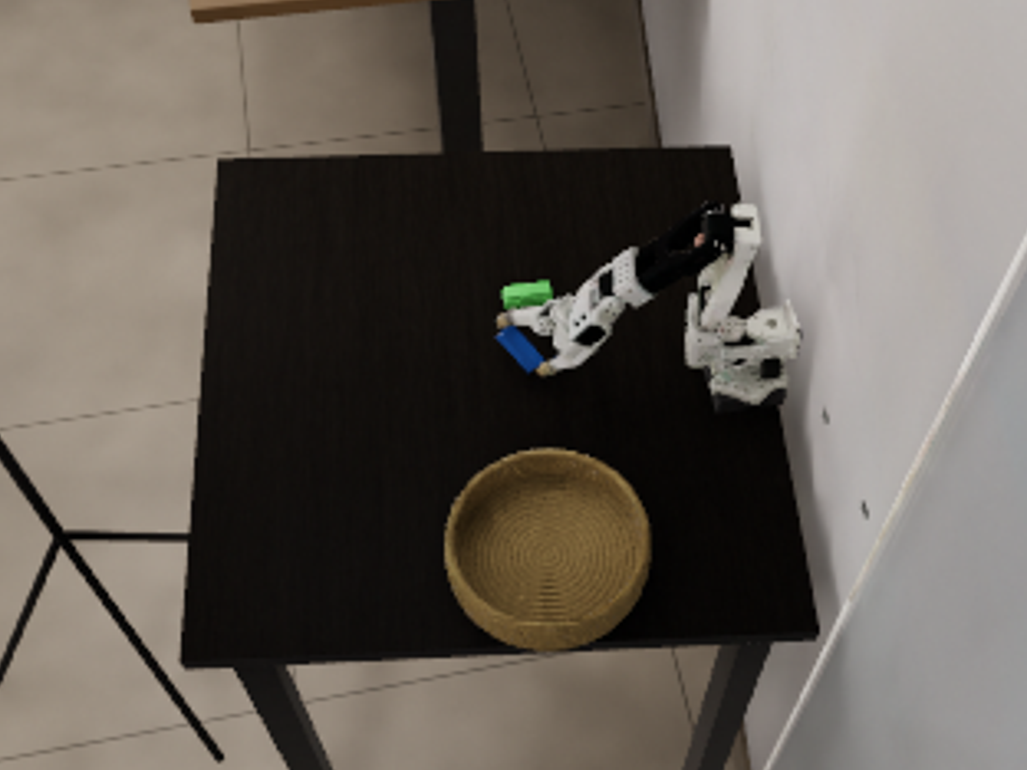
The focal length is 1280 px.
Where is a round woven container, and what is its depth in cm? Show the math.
Location: (528, 538)
Endpoints: (445, 549), (650, 549)
Apparent span = 650 - 445 = 205 px
Actual span ≈ 20.5 cm
Depth = focal length · actual span / apparent span = 1280 · 20.5 / 205 = 128.0 cm
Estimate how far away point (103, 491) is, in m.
2.180
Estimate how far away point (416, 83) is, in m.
2.764
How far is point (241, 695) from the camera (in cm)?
199.7
